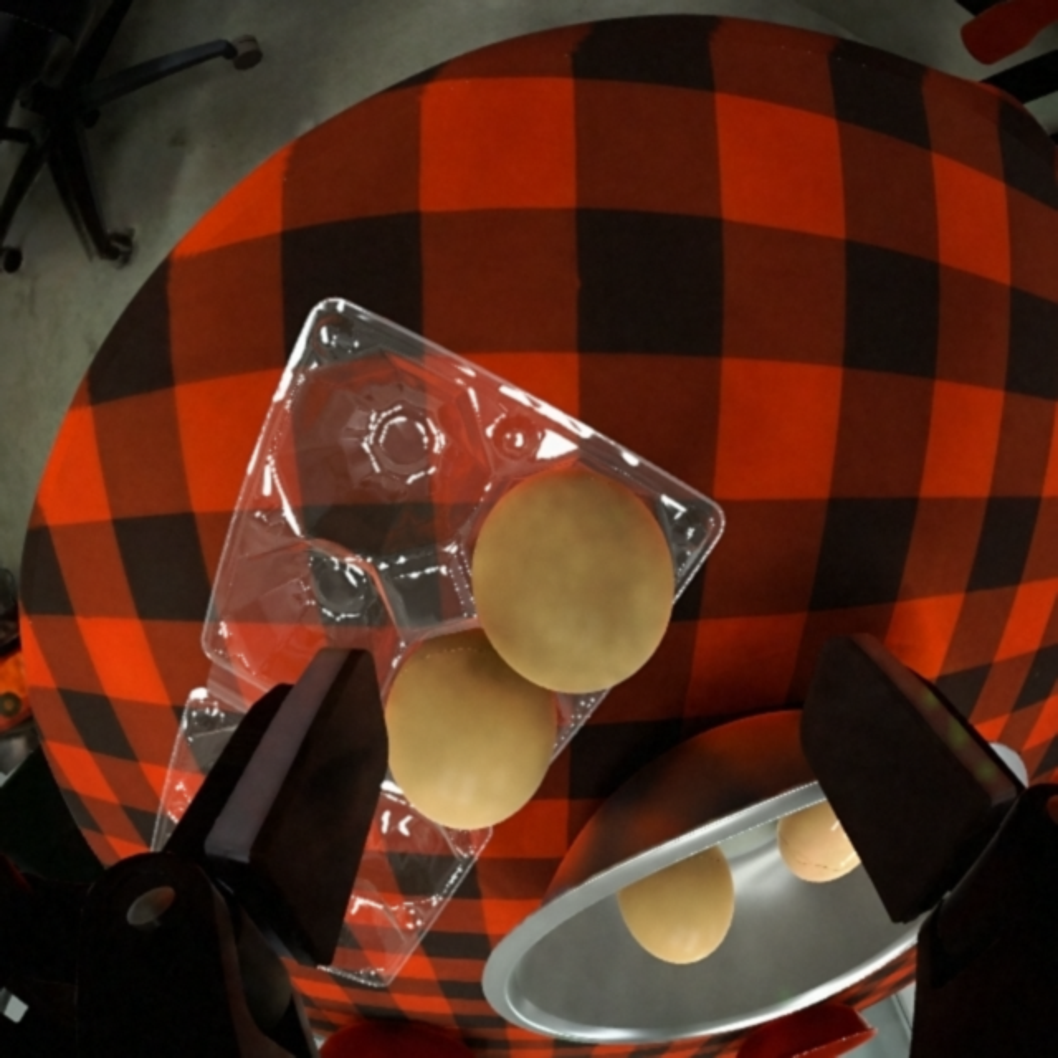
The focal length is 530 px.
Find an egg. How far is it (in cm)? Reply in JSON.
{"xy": [576, 579], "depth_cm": 8.7}
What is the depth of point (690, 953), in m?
0.133
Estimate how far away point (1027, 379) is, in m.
0.131
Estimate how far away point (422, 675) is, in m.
0.118
